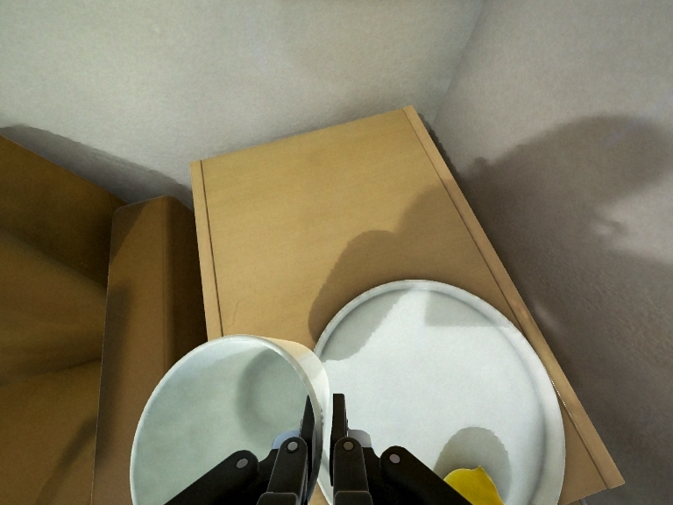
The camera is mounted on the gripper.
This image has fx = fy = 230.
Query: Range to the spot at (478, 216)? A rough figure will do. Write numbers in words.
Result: Forty-six centimetres
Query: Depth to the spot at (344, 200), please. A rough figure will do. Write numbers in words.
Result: Thirty-four centimetres
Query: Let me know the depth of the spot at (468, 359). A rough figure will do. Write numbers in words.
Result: Twenty-six centimetres
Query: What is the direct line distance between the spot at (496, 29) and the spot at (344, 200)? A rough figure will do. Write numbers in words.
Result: Thirty-two centimetres
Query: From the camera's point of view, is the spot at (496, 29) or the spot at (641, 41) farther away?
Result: The spot at (496, 29)
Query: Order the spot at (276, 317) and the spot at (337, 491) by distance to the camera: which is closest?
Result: The spot at (337, 491)
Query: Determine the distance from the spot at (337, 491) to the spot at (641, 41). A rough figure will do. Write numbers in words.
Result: Forty centimetres
